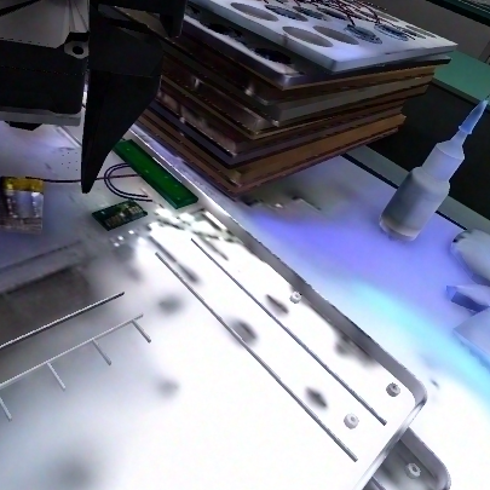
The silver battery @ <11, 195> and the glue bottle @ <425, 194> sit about 25.3 cm from each other.
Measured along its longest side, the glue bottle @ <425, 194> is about 5.0 cm.
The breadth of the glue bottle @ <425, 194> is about 2.8 cm.
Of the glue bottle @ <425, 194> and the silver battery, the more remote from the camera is the glue bottle.
